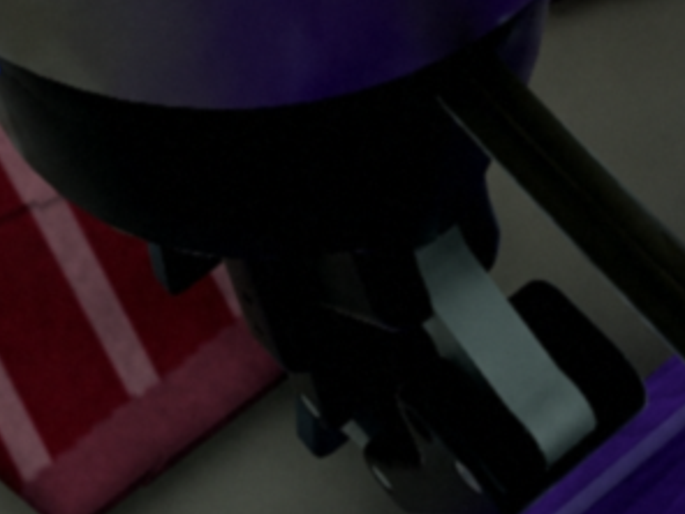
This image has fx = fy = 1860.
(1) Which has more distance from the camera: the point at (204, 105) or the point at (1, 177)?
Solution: The point at (1, 177).
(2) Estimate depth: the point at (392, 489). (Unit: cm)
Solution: 29.9 cm.
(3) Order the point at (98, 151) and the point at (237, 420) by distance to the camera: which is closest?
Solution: The point at (98, 151).
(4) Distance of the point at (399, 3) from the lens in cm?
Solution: 16.4 cm.
